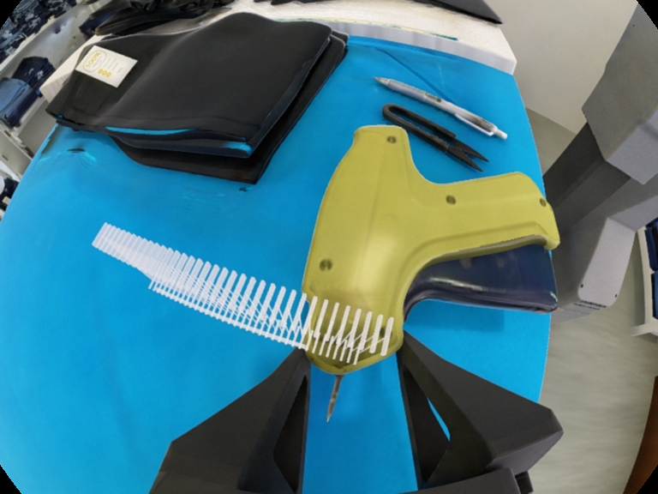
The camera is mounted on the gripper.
* **depth reading for the translucent white pen at column 453, row 109:** 21 centimetres.
* **depth reading for the black thread snips at column 441, row 144:** 20 centimetres.
* **depth reading for the yellow-green tagging gun at column 372, row 243:** 11 centimetres.
* **depth reading for the spot at pixel column 139, row 316:** 17 centimetres.
* **depth reading for the spot at pixel column 209, row 374:** 15 centimetres.
* **depth reading for the spot at pixel column 133, row 219:** 20 centimetres.
